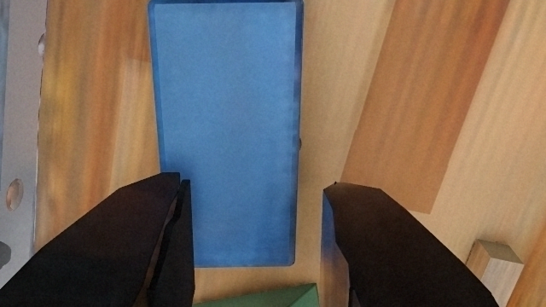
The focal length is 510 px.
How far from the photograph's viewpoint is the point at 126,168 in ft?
0.458

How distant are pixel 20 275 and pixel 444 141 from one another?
0.110 m

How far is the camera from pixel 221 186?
109mm

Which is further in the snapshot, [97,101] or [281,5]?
[97,101]

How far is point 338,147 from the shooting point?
0.138m

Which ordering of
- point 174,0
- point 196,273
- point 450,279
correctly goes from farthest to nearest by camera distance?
1. point 196,273
2. point 174,0
3. point 450,279

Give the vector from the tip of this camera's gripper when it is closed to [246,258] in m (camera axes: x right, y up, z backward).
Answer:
(-0.003, -0.008, -0.020)

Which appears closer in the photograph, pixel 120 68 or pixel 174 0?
pixel 174 0

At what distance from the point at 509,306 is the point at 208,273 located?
9.2 cm

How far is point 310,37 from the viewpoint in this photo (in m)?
0.128

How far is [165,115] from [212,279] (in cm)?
6.6

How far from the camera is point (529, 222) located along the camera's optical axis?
14.7 centimetres

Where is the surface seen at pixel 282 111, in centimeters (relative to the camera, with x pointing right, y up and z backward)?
(0.2, 0.9, -10.4)

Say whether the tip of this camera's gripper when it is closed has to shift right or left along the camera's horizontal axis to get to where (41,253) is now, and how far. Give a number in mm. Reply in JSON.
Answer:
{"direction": "left", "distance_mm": 26}

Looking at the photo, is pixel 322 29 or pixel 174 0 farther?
pixel 322 29

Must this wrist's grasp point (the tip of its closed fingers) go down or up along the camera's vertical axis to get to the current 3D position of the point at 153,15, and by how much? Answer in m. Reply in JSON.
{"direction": "up", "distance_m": 0.042}

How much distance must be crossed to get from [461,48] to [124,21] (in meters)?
0.084

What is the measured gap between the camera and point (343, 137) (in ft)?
0.450

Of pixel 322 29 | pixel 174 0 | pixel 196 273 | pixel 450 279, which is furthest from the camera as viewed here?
pixel 196 273

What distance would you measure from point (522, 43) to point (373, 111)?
40mm

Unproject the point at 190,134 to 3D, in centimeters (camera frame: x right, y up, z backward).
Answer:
(-1.7, 0.4, -10.5)

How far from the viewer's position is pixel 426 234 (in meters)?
0.071

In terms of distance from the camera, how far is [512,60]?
130 mm

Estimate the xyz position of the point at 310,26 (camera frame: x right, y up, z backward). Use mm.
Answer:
(9, 31, -127)

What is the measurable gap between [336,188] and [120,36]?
72mm

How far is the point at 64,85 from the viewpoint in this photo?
131 mm

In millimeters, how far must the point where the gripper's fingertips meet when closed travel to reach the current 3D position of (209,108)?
28
